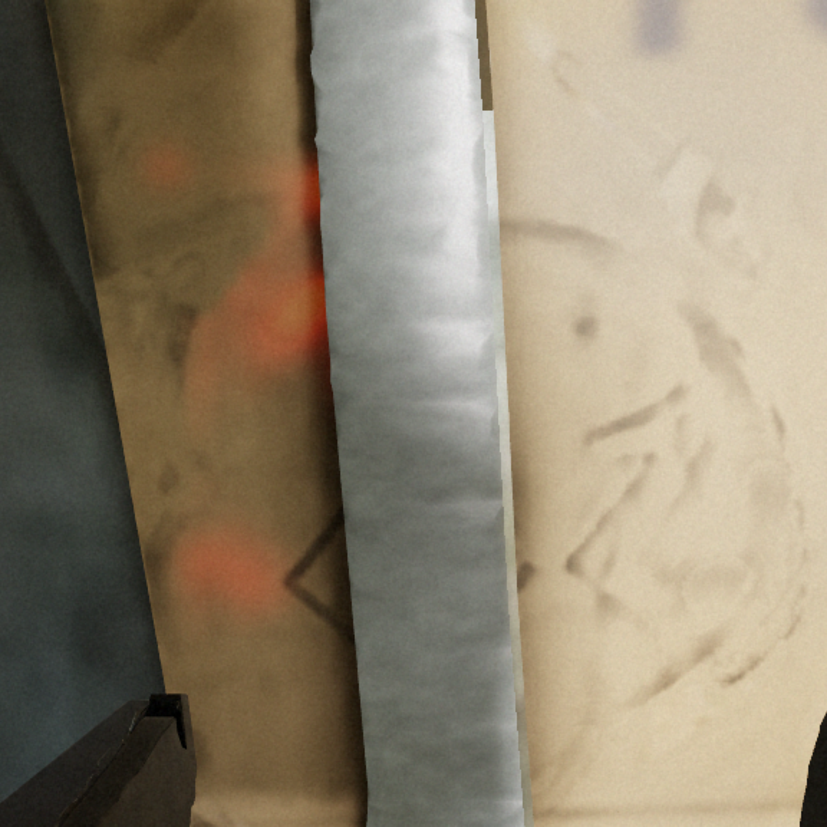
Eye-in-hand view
Query: How far is point <761, 26> from my fingertips in cm? Number only.
Result: 10.2
Query: If the gripper were to line up with point <563, 218>, would it shift left or right?
Result: right
Query: After a 10 centimetres push forward along its pointing axis, is the end effector still shy of point <563, 218>? Write 1 for yes and 0 for no.
Result: 0
